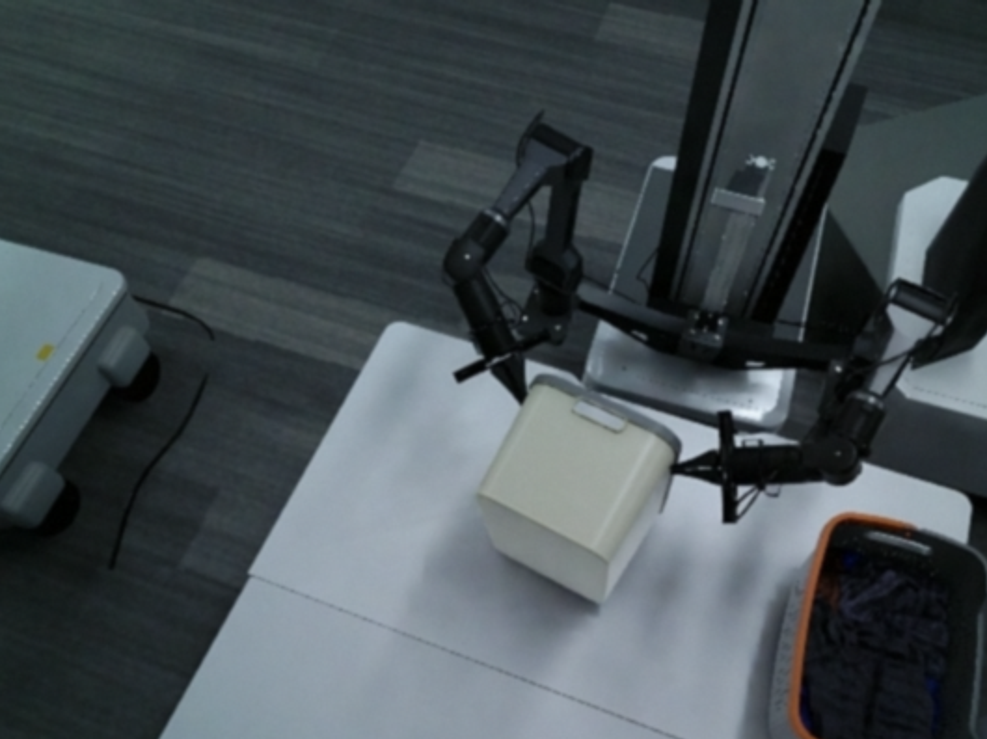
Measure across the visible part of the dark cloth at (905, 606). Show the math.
Actual size ~ 11.9 cm
Opposite edges: (887, 634), (927, 575)
Size in the image = sqrt((927 - 887)**2 + (634 - 575)**2) = 71 px
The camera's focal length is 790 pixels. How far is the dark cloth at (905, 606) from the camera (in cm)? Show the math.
Depth = focal length * actual size / size in the image = 790 * 11.9 / 71 = 132.4 cm
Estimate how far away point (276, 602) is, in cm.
137.6
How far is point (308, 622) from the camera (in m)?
1.359
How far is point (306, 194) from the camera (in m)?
2.814
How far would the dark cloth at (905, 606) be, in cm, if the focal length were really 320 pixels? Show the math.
Depth = focal length * actual size / size in the image = 320 * 11.9 / 71 = 53.6 cm
